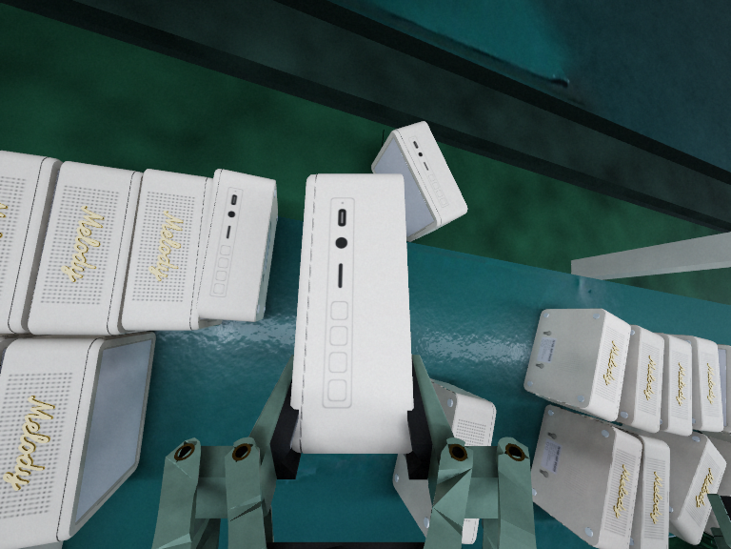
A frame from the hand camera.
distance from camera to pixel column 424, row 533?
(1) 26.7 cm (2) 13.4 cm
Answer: (1) 26.7 cm
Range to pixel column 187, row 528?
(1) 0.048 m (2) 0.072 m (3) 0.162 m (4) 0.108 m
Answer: (2) 0.072 m
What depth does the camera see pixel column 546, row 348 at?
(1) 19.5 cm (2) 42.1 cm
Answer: (2) 42.1 cm
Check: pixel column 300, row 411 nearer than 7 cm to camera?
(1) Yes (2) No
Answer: (2) No
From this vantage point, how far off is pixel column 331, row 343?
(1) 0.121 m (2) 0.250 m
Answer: (1) 0.121 m
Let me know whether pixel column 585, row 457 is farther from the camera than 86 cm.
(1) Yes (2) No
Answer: (2) No
